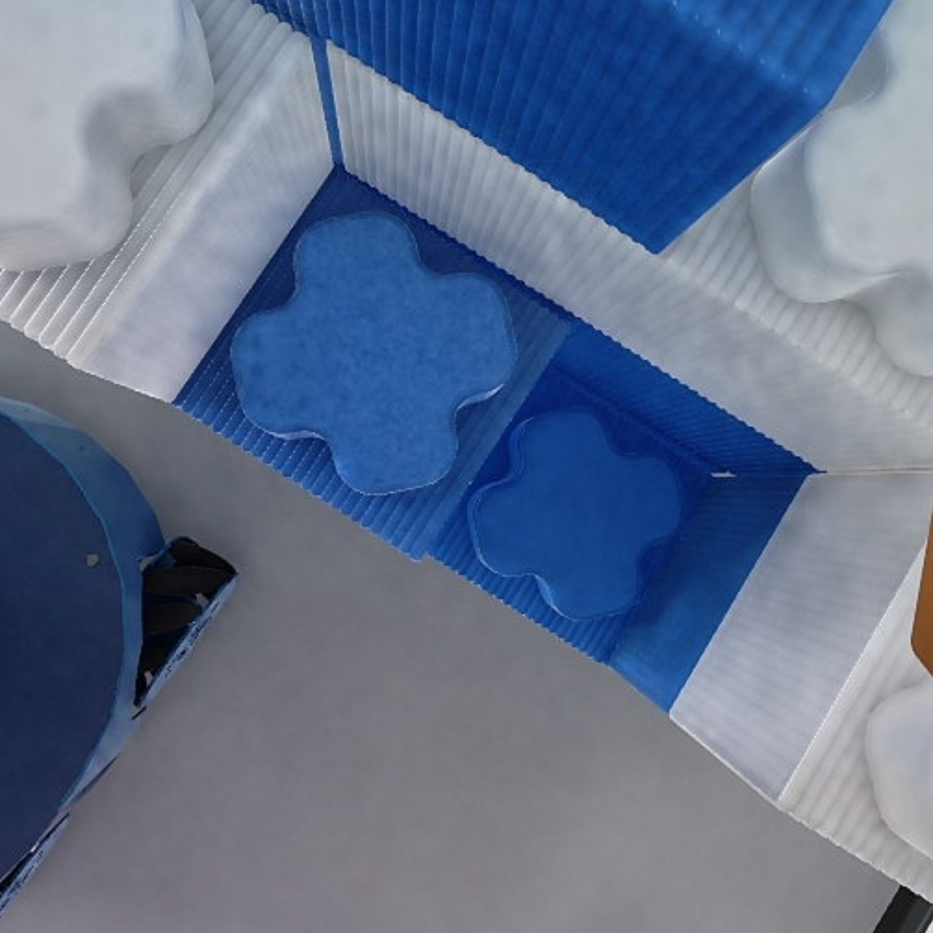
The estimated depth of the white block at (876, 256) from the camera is 33.4 cm.
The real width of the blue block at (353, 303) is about 15.1 cm.
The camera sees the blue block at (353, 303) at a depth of 46.9 cm.
